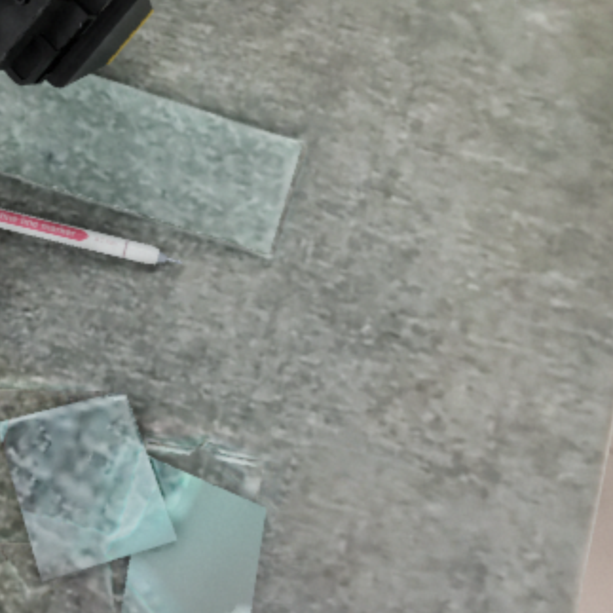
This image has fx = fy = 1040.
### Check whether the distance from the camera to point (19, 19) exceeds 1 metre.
no

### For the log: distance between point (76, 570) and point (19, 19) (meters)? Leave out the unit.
0.276

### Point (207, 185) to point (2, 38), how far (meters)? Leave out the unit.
0.164

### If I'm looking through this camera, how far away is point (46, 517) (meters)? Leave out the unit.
0.532

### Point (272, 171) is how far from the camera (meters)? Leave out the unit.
0.561

